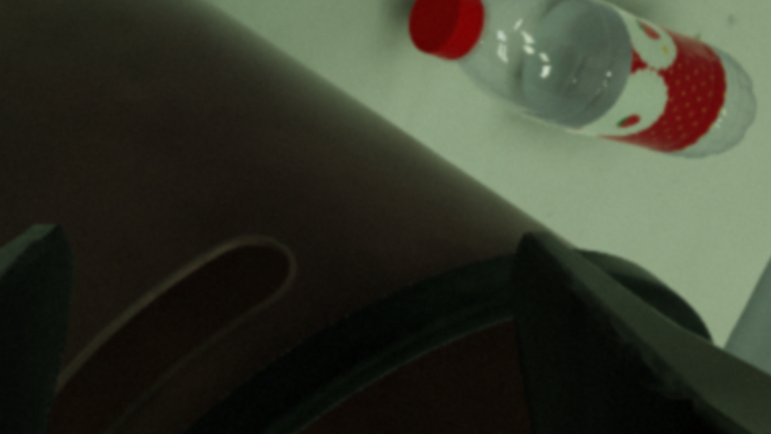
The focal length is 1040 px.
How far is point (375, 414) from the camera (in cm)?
37.9
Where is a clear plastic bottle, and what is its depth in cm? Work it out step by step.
Position in the image: (527, 46)
Edges: (580, 133), (626, 12)
Apparent size = sqrt((626 - 580)^2 + (133 - 12)^2) = 129 px
Physical size: about 6.1 cm
Distance = focal length * physical size / apparent size = 1040 * 6.1 / 129 = 49.2 cm
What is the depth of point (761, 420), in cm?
8.4
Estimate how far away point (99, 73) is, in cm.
28.1
